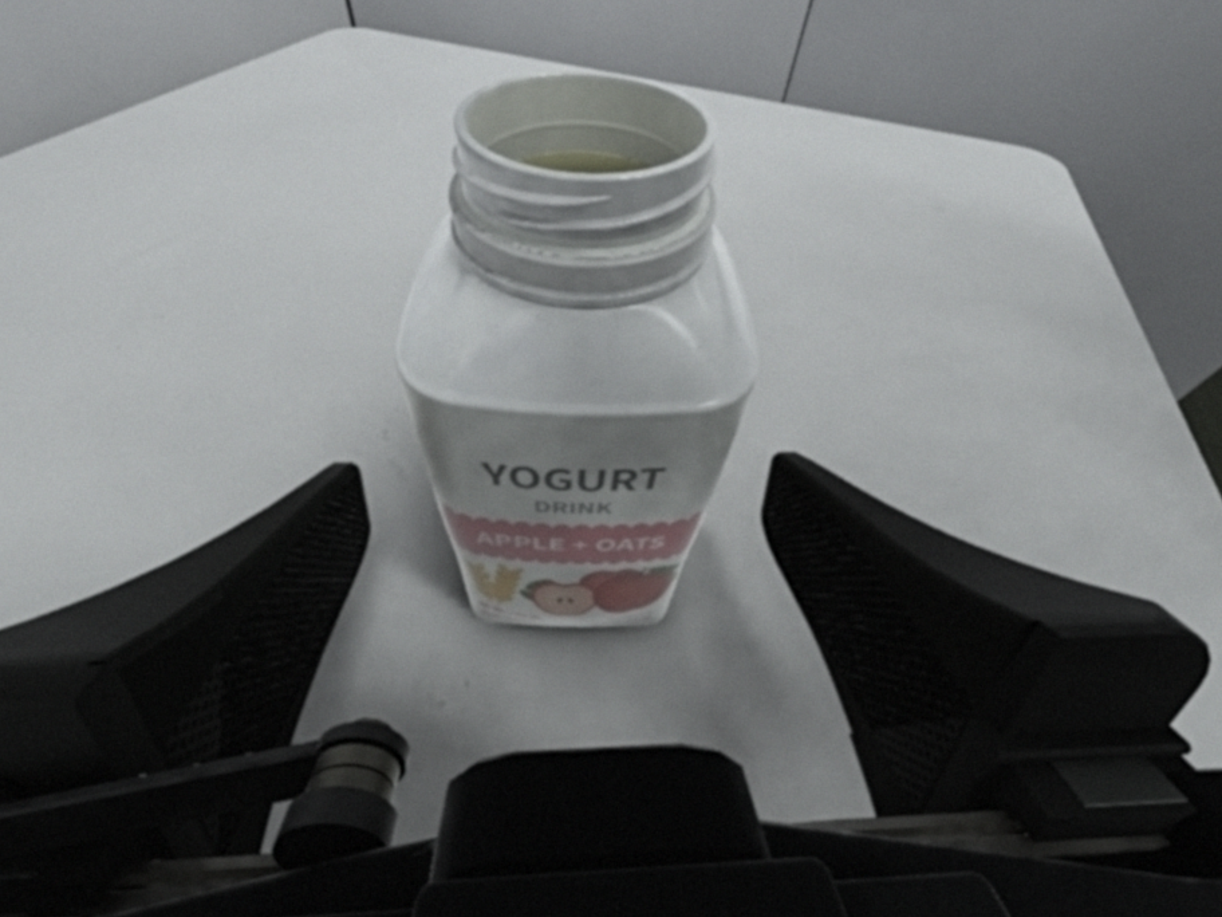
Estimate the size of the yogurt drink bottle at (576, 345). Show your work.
Real size: about 11.4 cm
Opposite edges: (576, 71), (576, 625)
Apparent size = 625 - 71 = 554 px
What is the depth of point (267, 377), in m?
0.201
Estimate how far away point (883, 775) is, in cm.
8.5
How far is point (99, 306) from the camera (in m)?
0.223
